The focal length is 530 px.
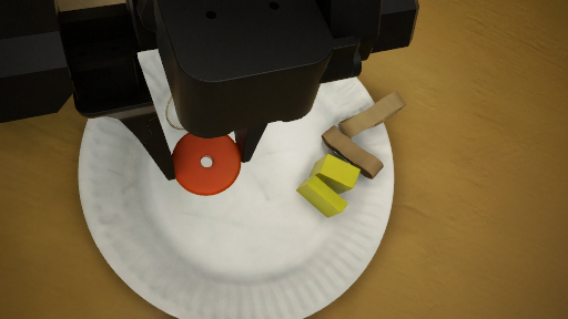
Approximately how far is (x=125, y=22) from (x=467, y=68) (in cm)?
33.8

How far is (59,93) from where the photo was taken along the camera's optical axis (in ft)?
0.623

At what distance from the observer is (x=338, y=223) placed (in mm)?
398

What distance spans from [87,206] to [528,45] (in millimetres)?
402

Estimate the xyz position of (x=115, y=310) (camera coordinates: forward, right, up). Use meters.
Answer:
(0.352, -0.112, -0.101)

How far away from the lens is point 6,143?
14.00 inches

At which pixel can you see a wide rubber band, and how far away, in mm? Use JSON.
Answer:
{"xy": [366, 168], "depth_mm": 384}

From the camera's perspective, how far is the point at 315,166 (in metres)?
0.394

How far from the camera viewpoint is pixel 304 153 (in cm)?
40.4

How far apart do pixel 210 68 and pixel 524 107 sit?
39.8cm

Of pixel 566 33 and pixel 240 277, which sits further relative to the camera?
pixel 566 33

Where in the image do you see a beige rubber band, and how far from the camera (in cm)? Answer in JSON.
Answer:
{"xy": [355, 121], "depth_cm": 39.2}

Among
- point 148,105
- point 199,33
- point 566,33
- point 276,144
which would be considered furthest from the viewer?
point 566,33

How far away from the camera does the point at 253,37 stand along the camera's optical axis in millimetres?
155

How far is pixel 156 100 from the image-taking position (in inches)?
15.00

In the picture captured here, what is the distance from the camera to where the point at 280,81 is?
15.6 centimetres

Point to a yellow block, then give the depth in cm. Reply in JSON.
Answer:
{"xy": [334, 202], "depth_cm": 37.3}

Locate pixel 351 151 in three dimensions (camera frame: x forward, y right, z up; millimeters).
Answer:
(392, 50, 6)

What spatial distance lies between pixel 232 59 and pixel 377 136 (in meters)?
0.272

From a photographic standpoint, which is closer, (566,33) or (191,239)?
(191,239)
